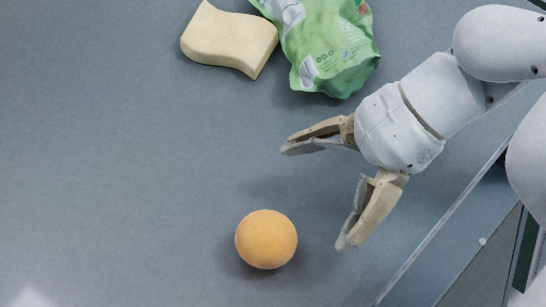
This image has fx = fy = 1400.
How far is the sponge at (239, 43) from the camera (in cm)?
172.7
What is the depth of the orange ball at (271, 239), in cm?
155.6
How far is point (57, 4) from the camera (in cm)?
179.5
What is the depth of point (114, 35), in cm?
176.6
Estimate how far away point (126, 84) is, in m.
1.73
